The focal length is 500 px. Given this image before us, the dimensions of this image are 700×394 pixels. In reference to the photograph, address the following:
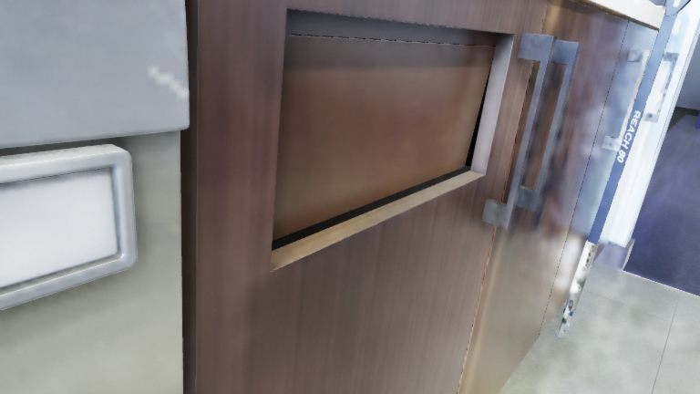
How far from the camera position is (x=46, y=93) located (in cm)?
16.0

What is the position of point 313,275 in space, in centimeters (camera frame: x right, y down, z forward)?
(-2.5, 5.5, 34.8)

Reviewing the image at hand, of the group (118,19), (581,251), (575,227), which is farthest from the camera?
(581,251)

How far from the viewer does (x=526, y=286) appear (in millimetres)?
923

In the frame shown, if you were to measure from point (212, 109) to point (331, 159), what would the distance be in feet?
0.444

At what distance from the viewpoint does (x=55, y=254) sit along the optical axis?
176mm

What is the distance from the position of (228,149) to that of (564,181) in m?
0.810

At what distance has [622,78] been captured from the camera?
1089 mm

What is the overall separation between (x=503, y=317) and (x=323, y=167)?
2.003 feet

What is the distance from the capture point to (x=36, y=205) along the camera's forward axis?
0.545 ft

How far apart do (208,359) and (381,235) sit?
0.574 feet

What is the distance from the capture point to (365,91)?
1.198 feet

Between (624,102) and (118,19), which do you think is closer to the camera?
(118,19)

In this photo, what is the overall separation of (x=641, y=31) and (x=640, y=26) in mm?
30

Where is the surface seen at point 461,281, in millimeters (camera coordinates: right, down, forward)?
(137, 103, 612)

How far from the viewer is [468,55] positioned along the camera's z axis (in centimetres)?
48.2

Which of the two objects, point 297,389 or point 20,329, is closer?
point 20,329

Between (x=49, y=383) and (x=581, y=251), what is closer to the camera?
(x=49, y=383)

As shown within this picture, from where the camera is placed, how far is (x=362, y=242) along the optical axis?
388mm

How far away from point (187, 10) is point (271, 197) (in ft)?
0.362

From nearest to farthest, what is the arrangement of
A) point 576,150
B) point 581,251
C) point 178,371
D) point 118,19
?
1. point 118,19
2. point 178,371
3. point 576,150
4. point 581,251

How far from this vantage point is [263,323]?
12.53 inches

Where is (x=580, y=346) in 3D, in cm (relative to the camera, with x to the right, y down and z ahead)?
(62.5, 40.5, 135.4)
